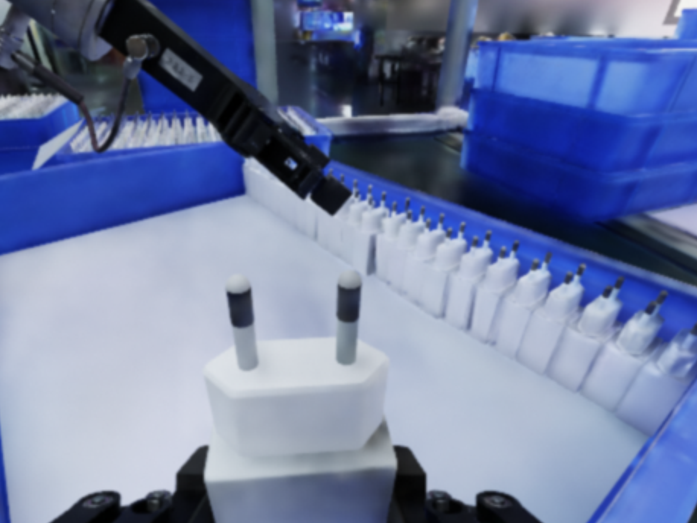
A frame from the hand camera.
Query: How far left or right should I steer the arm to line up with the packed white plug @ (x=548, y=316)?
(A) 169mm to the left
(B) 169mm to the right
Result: (B) 169mm to the right
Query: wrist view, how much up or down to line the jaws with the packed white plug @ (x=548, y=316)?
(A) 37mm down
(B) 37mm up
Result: (B) 37mm up
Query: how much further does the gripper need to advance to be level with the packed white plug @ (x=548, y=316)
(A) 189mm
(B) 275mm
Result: (A) 189mm
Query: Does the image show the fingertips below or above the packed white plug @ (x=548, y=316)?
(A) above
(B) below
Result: (B) below
